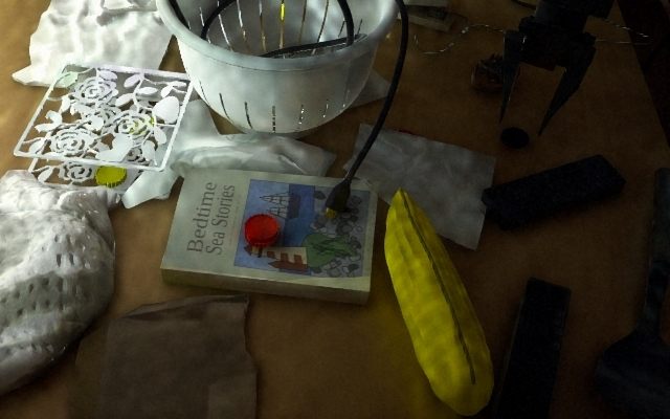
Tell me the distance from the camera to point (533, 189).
82.3 cm

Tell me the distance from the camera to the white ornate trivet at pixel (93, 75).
88.7 cm

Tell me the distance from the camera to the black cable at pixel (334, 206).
75.5 cm

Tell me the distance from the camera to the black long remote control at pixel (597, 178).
84.2 cm

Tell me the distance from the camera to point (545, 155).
88.9 cm

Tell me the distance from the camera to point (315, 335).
70.3 cm

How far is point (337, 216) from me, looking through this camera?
76.6 cm

